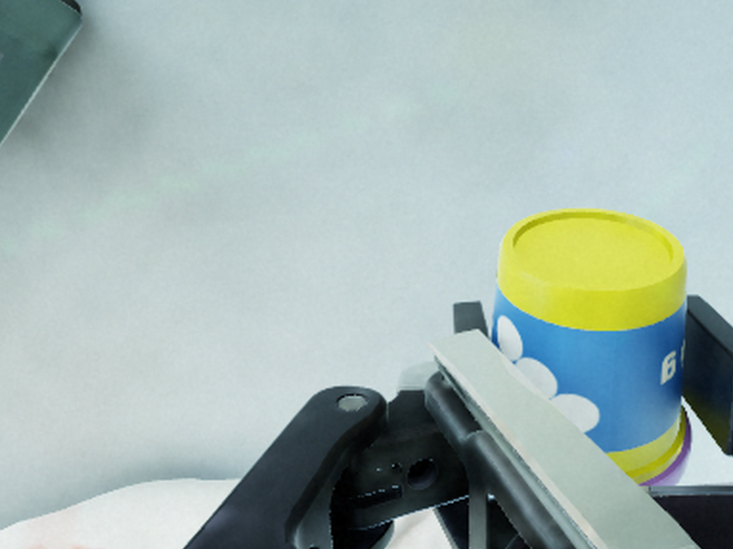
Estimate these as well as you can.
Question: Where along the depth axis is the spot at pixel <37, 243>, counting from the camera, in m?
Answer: 0.211

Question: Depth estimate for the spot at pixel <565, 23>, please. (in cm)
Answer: 17.0

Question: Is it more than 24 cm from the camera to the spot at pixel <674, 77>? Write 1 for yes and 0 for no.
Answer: 0

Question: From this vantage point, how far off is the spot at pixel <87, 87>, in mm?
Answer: 180

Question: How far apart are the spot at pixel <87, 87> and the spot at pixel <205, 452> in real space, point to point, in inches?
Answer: 5.9

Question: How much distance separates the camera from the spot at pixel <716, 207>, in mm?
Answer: 209

